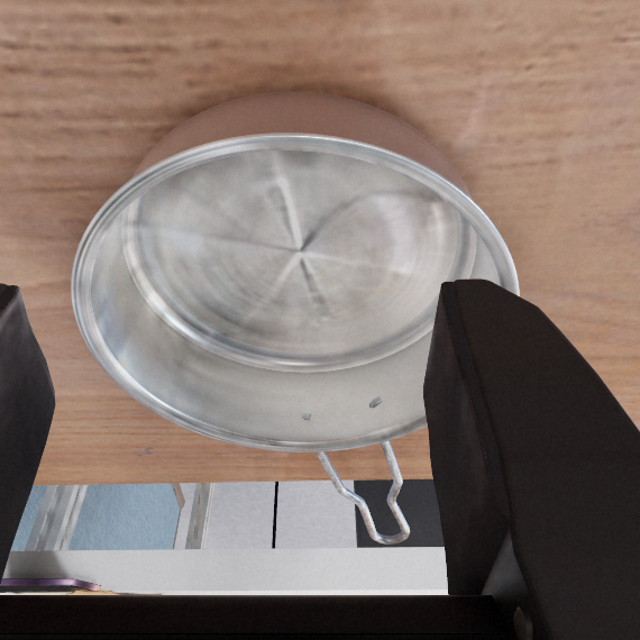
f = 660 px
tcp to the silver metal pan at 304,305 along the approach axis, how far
That'd be 6.9 cm.
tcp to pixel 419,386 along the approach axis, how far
That'd be 5.0 cm.
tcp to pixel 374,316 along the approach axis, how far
That'd be 6.9 cm.
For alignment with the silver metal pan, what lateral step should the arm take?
0.8 cm to the right.
